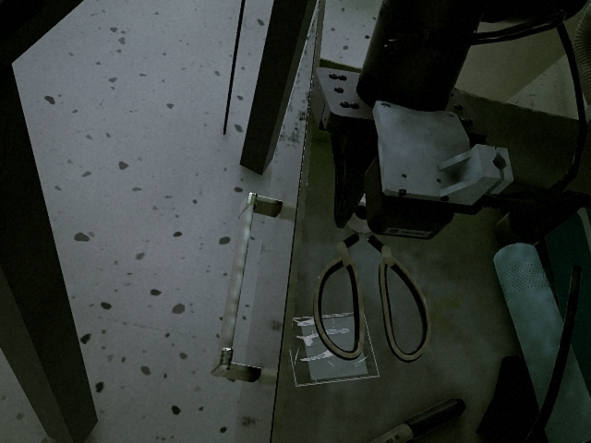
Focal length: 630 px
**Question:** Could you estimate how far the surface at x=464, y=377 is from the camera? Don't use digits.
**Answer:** Four hundred eighty-seven millimetres.

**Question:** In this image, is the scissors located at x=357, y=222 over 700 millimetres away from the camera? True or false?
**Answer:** False.

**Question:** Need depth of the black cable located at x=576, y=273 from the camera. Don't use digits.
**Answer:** Four hundred eighty-six millimetres.

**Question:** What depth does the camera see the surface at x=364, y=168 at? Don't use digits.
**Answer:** Three hundred eighty-six millimetres.

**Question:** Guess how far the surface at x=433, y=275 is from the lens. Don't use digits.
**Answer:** Five hundred thirty millimetres.

